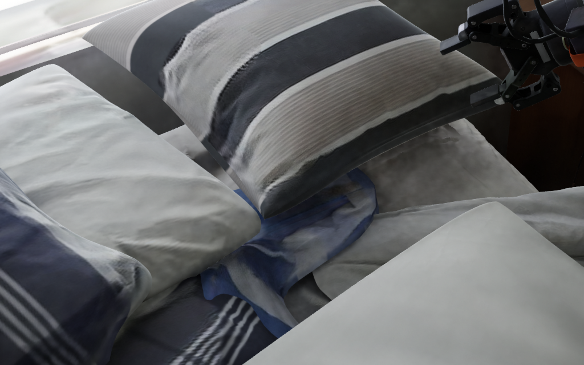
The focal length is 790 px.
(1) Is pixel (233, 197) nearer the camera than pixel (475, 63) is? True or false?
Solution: True.
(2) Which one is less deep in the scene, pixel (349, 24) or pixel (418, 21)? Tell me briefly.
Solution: Pixel (349, 24) is the nearer one.
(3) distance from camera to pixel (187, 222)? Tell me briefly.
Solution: It's about 87.0 cm away.
